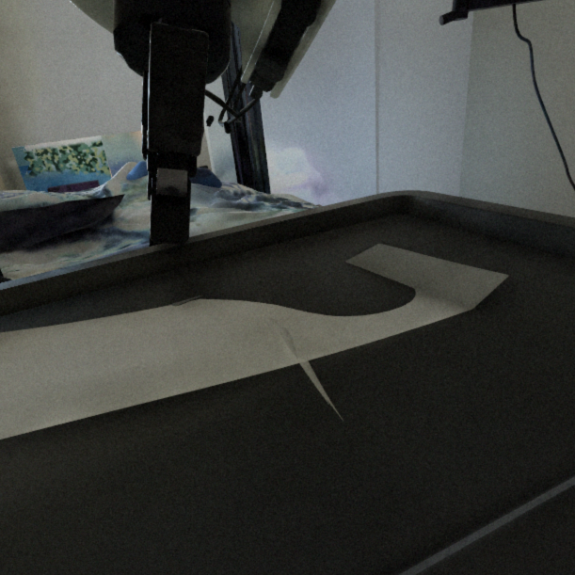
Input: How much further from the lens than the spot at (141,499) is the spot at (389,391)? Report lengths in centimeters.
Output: 2.7 cm
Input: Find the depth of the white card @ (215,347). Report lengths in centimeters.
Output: 15.4 cm
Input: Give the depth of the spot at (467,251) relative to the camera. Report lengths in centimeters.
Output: 22.3 cm
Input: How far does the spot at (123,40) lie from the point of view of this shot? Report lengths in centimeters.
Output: 25.6 cm
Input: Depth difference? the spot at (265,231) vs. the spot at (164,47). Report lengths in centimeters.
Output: 7.1 cm
